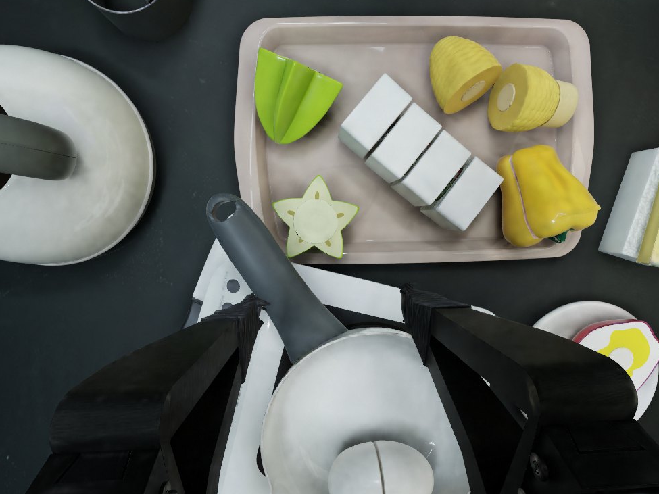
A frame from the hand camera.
larger camera distance the surface at <170, 298> or the green half star fruit seen at <286, 87> ... the surface at <170, 298>
the surface at <368, 113> z-depth ... 20.9 centimetres
extra camera distance the surface at <455, 86> compared to the surface at <158, 361> ... 12.6 centimetres
